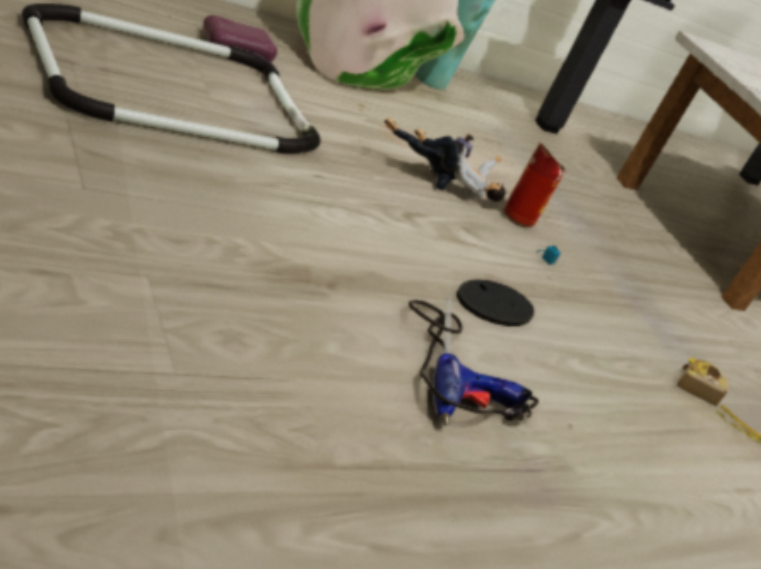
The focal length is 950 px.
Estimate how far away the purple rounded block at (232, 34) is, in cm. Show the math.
Real size ≈ 11.6 cm
Edge pixels: (203, 24), (276, 49)
Size in pixels = sqrt((276 - 203)^2 + (49 - 24)^2) = 77 px
Depth = focal length * real size / size in pixels = 950 * 11.6 / 77 = 143.1 cm
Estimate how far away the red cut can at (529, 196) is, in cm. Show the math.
Real size ≈ 12.3 cm
Edge pixels: (514, 223), (552, 157)
Size in pixels = sqrt((552 - 514)^2 + (223 - 157)^2) = 76 px
Depth = focal length * real size / size in pixels = 950 * 12.3 / 76 = 153.8 cm
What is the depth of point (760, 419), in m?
1.370
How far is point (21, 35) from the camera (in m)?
1.265
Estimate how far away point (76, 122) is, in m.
1.164
